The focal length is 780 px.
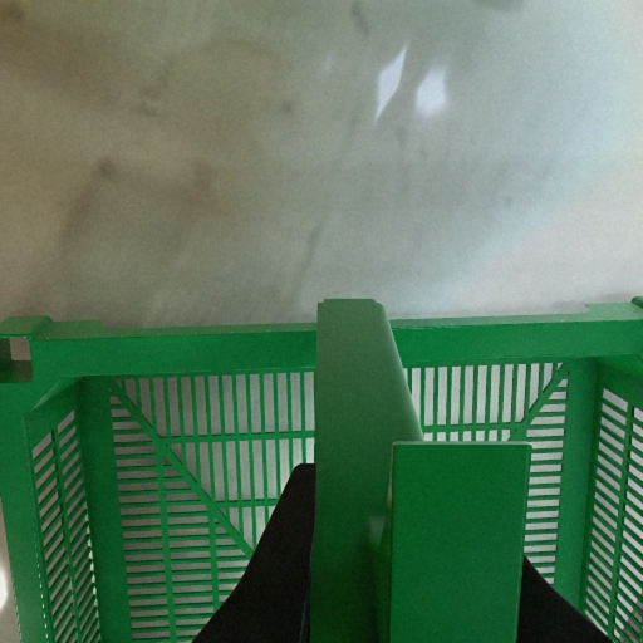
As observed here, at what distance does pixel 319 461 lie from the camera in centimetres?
12.1

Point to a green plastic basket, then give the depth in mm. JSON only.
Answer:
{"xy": [82, 356], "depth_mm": 272}

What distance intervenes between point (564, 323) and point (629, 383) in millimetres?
59

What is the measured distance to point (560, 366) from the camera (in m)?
0.342

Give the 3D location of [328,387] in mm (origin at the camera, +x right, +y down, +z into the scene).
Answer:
(1, 13, 152)

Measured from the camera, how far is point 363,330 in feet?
0.619

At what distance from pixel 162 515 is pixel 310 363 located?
0.120 metres

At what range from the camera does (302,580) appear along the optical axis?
3.46 inches

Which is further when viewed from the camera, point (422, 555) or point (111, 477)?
point (111, 477)

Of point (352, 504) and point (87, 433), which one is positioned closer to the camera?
point (352, 504)

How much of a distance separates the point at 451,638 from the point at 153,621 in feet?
1.062

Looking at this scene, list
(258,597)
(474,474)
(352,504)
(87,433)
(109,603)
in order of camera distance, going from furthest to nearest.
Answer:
(109,603)
(87,433)
(352,504)
(258,597)
(474,474)

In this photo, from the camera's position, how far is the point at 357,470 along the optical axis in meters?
0.118

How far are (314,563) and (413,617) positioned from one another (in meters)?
0.028

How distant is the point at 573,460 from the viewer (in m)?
0.352

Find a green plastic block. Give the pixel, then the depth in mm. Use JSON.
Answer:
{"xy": [394, 529], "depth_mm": 66}

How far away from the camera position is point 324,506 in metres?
0.107

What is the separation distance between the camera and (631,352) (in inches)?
11.20

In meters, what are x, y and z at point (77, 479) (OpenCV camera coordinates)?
(-0.103, 0.067, 0.328)
